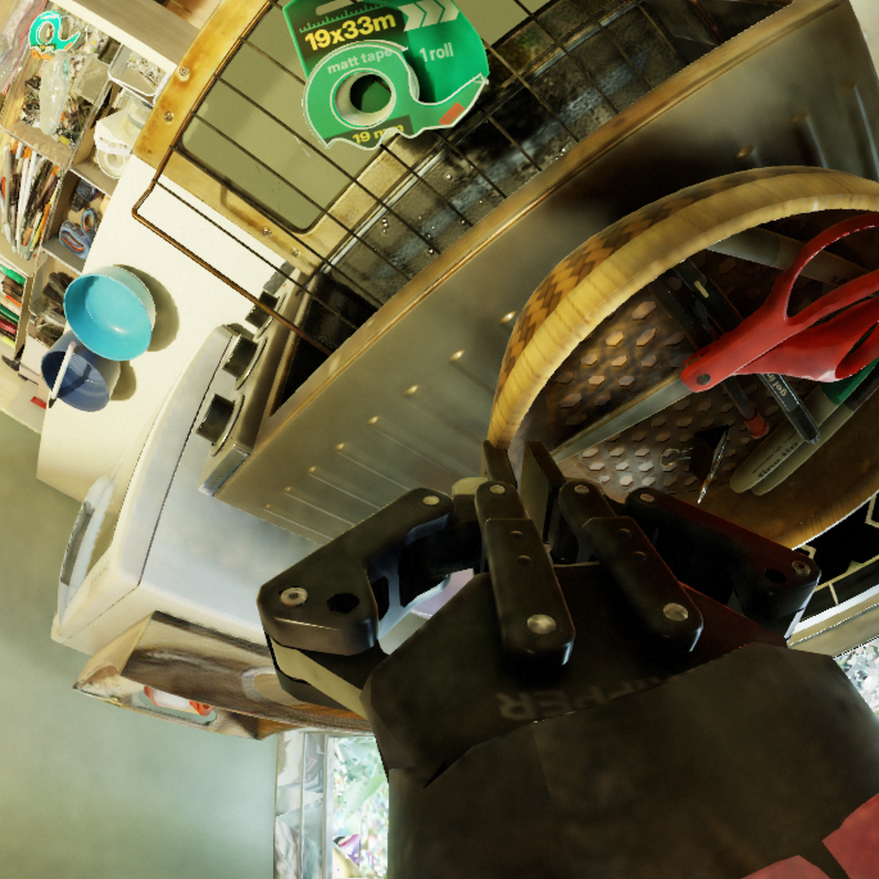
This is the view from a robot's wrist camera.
Given the gripper's current pointing direction, how far ahead of the fingertips is pixel (412, 266)?
23.5 centimetres from the fingertips.

Given the gripper's current pointing direction, how far ahead of the fingertips is the wire rack @ (163, 236)?
12.2 centimetres from the fingertips.

Given the gripper's current pointing direction, how far ahead of the fingertips is the wooden tray @ (199, 666)?
7.2 centimetres from the fingertips.

Given the gripper's current pointing direction, how far ahead of the fingertips is pixel (103, 606)?
10.6 centimetres from the fingertips.

